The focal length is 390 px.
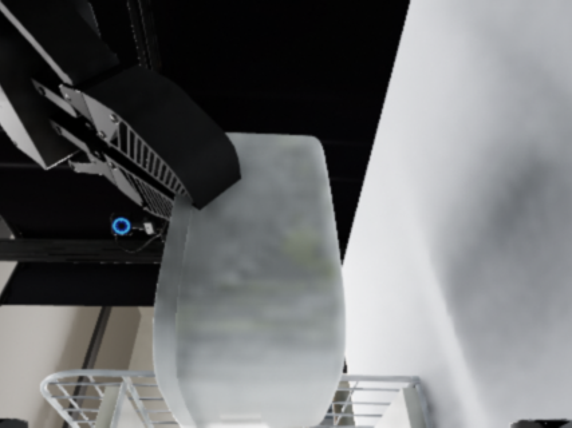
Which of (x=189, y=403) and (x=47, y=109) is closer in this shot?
(x=189, y=403)

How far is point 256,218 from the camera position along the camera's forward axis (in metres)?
0.142

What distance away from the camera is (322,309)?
12.4cm

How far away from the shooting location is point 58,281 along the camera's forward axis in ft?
4.710

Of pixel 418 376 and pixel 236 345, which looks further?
pixel 418 376

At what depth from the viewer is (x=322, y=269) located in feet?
0.429

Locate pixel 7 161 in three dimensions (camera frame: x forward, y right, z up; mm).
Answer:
(1189, -873, 166)

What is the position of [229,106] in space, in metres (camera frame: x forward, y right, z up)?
(1.127, -0.162, 0.310)

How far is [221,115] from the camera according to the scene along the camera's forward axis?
44.56 inches

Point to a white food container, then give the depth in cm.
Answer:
[268,246], 13.4 cm

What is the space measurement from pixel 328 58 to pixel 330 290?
99.6 cm

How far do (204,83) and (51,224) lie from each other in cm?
86.0

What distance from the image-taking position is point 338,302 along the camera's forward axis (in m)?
0.126

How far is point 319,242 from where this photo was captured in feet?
0.449

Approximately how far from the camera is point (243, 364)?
123mm

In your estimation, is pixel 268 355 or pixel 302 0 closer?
pixel 268 355

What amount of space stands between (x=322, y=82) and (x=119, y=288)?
3.361ft

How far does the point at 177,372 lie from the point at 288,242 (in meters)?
0.055
